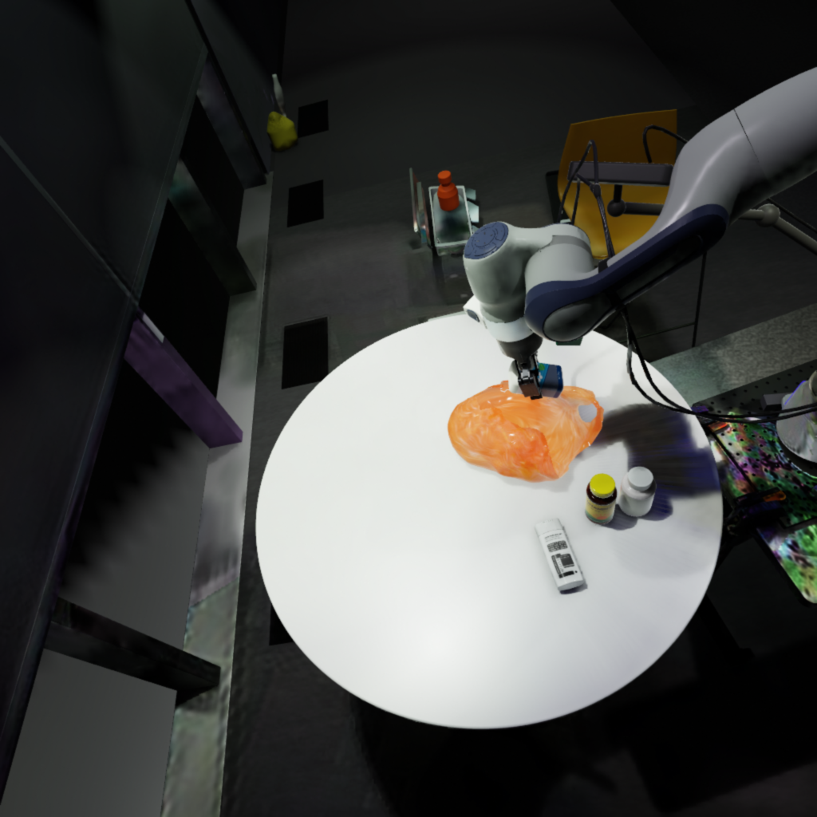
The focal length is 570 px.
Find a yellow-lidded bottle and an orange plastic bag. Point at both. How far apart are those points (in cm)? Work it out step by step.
Yellow-lidded bottle: pixel (601, 515), depth ≈ 98.1 cm
Orange plastic bag: pixel (529, 446), depth ≈ 102.8 cm
Offset in the image plane ≈ 16.3 cm
Depth offset = 102.8 − 98.1 = 4.7 cm
Distance = √(offset in the image plane² + depth offset²) = √(16.3² + 4.7²) = 17.0 cm
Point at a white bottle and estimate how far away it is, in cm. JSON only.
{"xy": [639, 501], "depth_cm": 96.1}
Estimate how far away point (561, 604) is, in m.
0.945
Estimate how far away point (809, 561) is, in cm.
102.3
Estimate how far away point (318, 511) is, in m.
1.150
